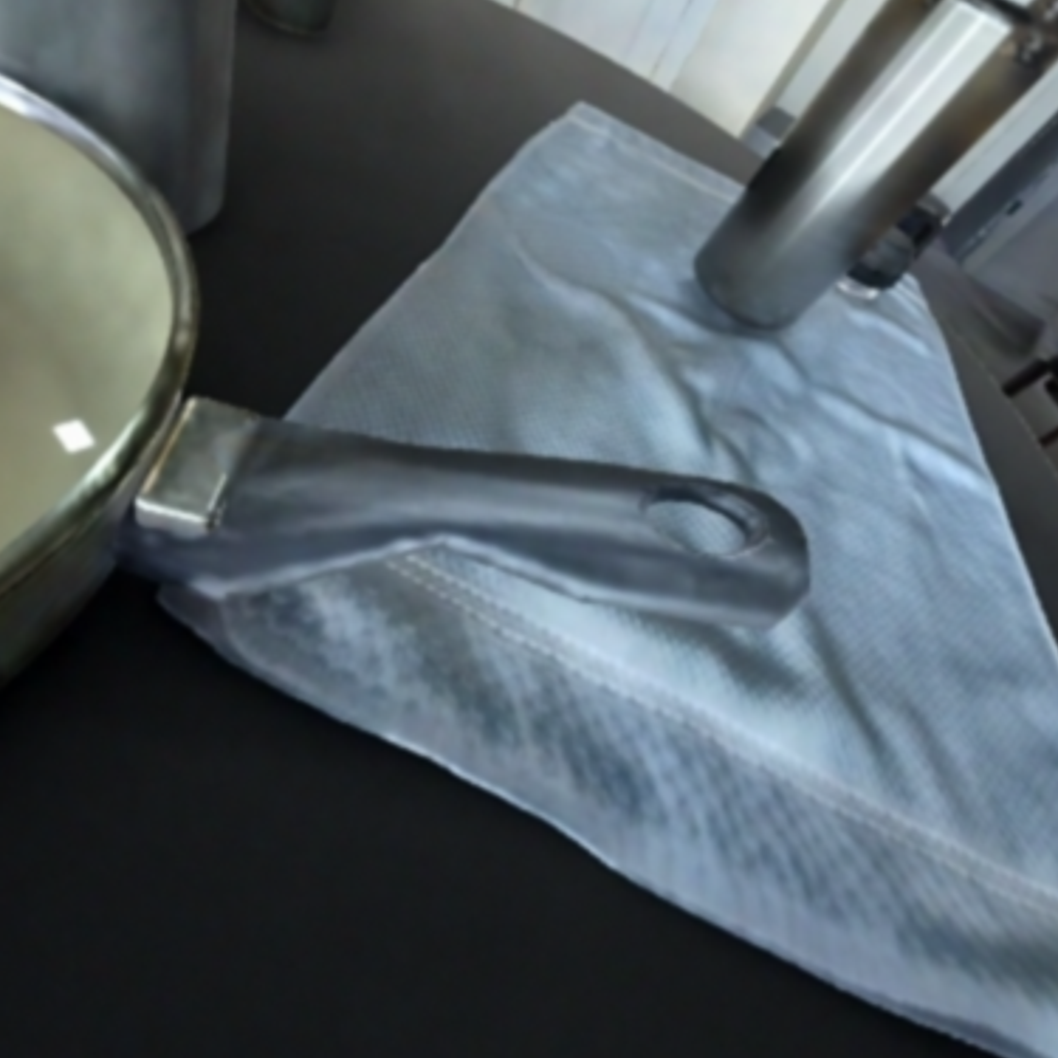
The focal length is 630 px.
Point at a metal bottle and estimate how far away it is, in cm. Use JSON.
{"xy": [938, 55], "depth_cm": 30.0}
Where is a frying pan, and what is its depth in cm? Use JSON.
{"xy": [229, 512], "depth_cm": 16.6}
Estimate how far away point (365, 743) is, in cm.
19.9
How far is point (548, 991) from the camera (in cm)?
17.5
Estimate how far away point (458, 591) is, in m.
0.24
